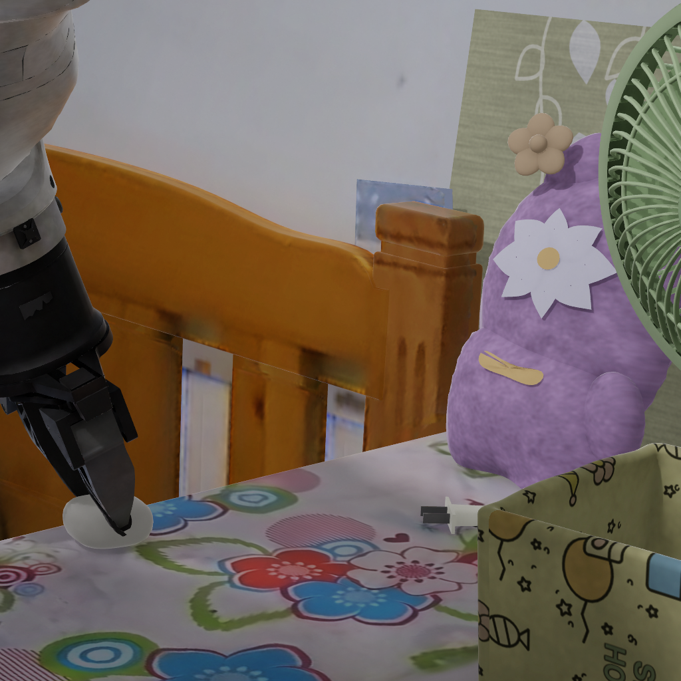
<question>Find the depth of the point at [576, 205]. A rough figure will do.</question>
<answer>116 cm</answer>
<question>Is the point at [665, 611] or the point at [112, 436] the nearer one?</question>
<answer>the point at [665, 611]</answer>
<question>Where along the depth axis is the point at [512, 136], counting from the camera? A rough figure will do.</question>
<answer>118 cm</answer>
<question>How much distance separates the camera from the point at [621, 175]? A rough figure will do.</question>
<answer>102 cm</answer>
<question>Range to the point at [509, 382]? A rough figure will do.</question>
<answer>117 cm</answer>
